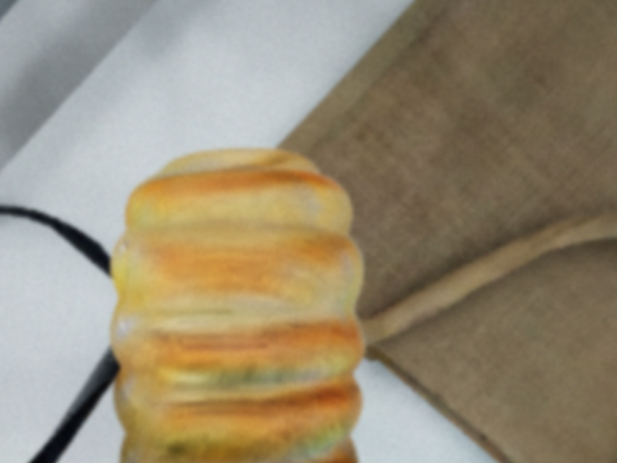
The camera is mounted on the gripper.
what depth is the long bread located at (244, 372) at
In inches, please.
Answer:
3.6 inches
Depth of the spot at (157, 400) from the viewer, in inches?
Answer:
3.4 inches
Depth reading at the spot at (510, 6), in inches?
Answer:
11.8 inches
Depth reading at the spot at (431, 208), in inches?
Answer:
10.8 inches
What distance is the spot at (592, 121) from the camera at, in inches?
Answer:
12.0 inches
